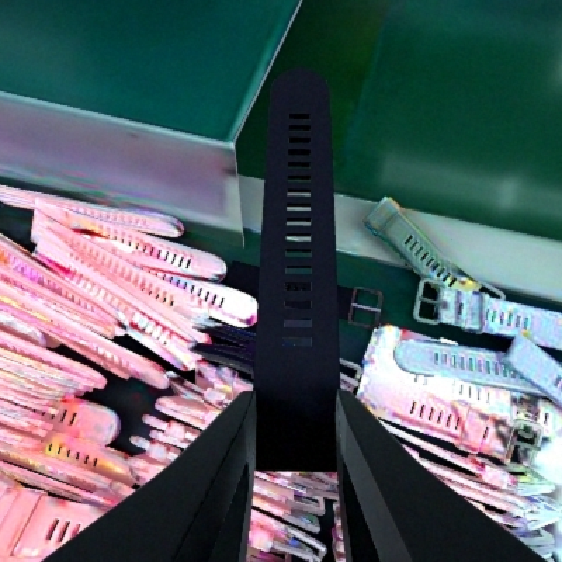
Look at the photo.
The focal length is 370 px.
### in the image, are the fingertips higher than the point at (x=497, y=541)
yes

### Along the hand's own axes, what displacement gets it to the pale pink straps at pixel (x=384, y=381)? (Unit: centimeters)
4.6 cm right, 6.2 cm down and 9.1 cm forward

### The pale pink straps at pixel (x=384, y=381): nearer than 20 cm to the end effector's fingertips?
yes

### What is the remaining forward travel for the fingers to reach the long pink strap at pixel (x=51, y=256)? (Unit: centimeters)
13.4 cm

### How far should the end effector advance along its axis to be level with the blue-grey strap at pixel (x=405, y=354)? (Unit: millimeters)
104 mm

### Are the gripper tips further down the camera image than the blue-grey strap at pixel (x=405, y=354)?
yes

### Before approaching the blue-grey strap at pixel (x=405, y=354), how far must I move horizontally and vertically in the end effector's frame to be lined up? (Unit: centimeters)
6.0 cm right and 5.4 cm down

